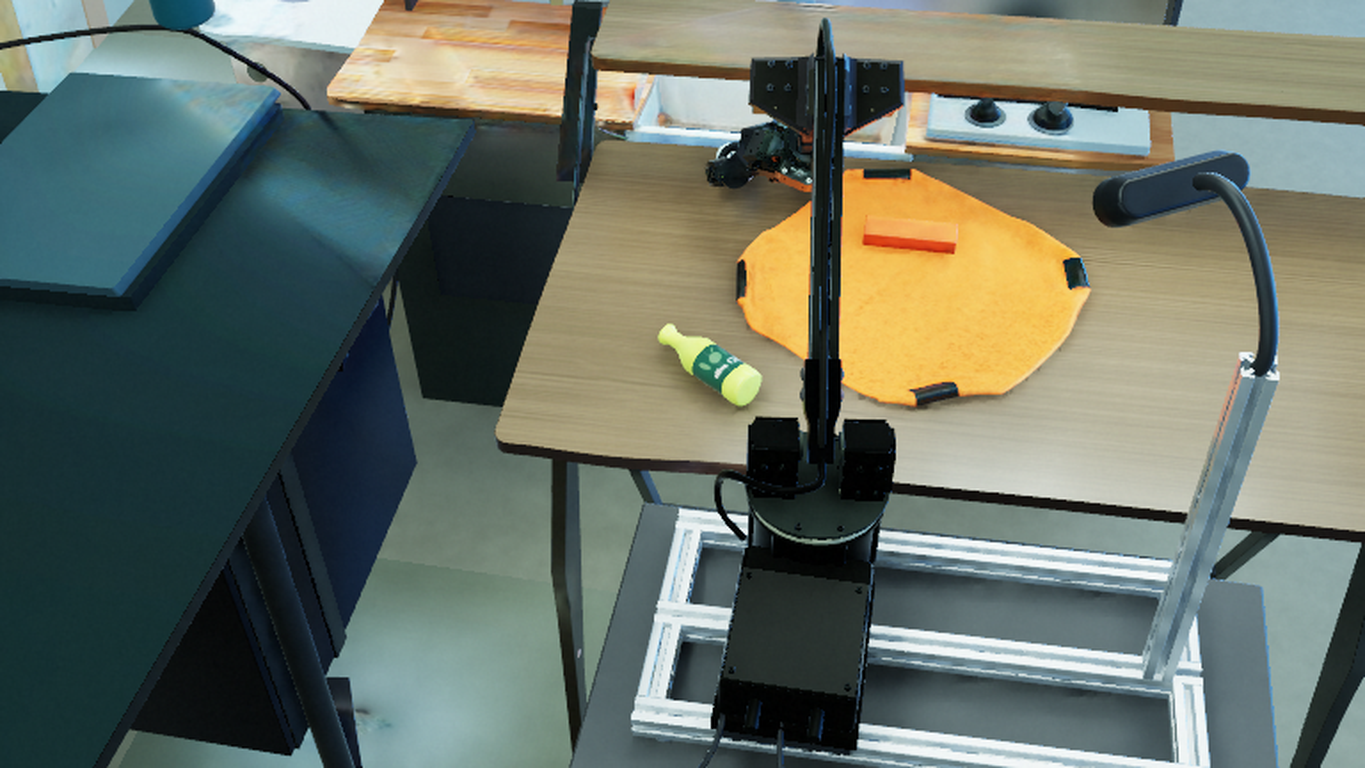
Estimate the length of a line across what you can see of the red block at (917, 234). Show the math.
Real size ~ 8.5 cm
Edges: (863, 229), (955, 239)
Apparent size = sqrt((955 - 863)**2 + (239 - 229)**2) = 93 px
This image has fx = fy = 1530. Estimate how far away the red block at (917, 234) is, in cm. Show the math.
Distance from the camera = focal length * real size / apparent size = 1530 * 8.5 / 93 = 139.8 cm
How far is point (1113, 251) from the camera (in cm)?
142.7
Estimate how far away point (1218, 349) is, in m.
1.33
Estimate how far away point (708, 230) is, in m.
1.46
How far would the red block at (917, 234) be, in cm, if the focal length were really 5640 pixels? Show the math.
Distance from the camera = focal length * real size / apparent size = 5640 * 8.5 / 93 = 515.5 cm
